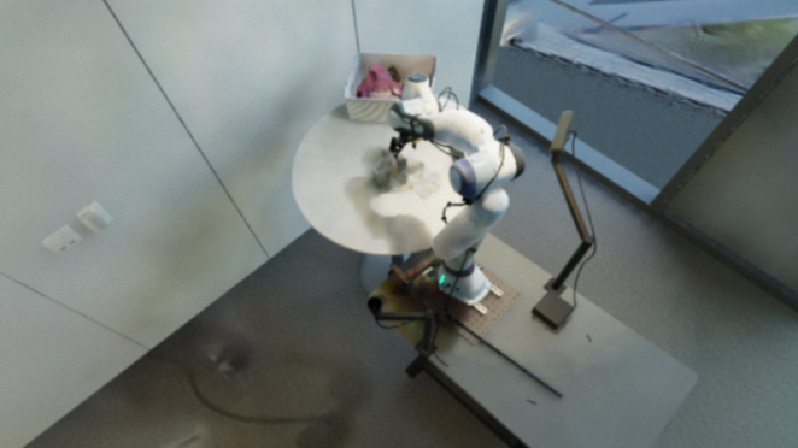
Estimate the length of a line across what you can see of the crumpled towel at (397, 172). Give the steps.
Physical size ≈ 30.1 cm
Endpoints: (372, 166), (439, 183)
Apparent size = √((439 − 372)² + (183 − 166)²) = 69 px
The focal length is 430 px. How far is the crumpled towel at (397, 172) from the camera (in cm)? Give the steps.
Depth = focal length × physical size / apparent size = 430 × 30.1 / 69 = 187.6 cm
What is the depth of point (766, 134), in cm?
205.7
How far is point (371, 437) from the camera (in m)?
2.46
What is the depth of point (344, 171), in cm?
193.4
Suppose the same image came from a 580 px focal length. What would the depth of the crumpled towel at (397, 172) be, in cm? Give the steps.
Depth = focal length × physical size / apparent size = 580 × 30.1 / 69 = 253.0 cm
